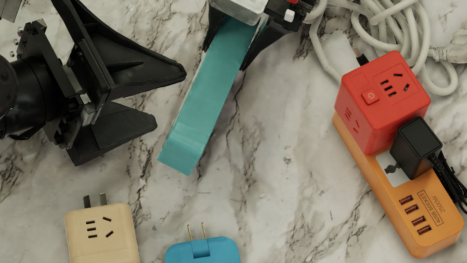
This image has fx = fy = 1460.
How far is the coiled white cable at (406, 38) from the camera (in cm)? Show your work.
Physical size ~ 11.5 cm
Endpoints: (351, 15), (464, 63)
Apparent size = sqrt((464 - 351)**2 + (63 - 15)**2) = 123 px
Distance from the camera = focal length * physical size / apparent size = 1460 * 11.5 / 123 = 136.5 cm
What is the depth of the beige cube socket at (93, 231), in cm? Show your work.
Physical size ~ 5.8 cm
Endpoints: (66, 236), (133, 225)
Apparent size = sqrt((133 - 66)**2 + (236 - 225)**2) = 68 px
Distance from the camera = focal length * physical size / apparent size = 1460 * 5.8 / 68 = 124.5 cm
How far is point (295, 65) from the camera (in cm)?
137.3
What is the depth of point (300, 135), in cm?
134.4
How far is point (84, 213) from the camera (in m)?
1.240
